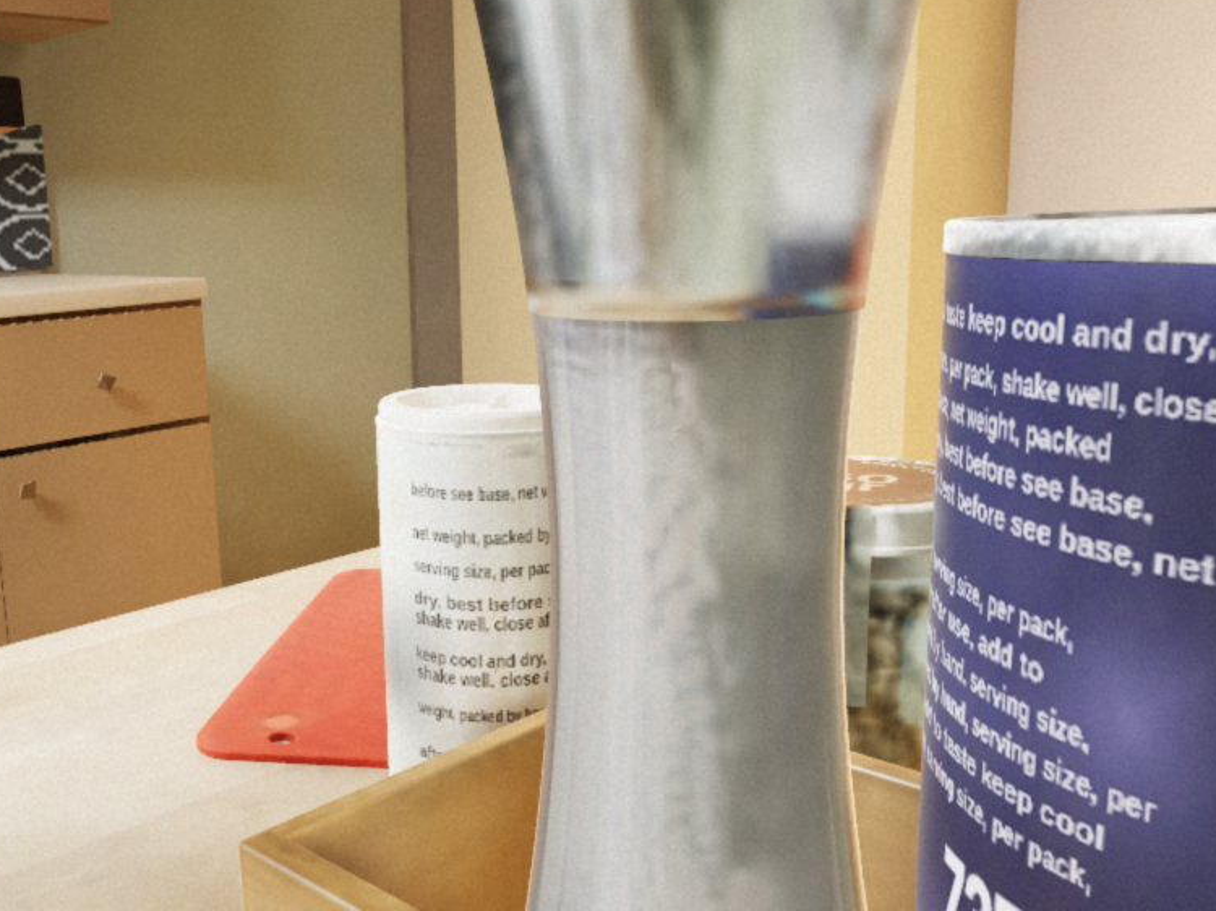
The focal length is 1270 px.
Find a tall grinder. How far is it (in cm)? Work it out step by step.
Pixel: (725, 607)
Edges: (549, 609), (843, 609)
Size in pixels = 843 - 549 = 294 px
Real size ≈ 4.0 cm
Depth = focal length × real size / size in pixels = 1270 × 4.0 / 294 = 17.3 cm
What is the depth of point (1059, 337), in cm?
11.6
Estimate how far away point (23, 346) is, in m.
2.075
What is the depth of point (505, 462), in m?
0.256
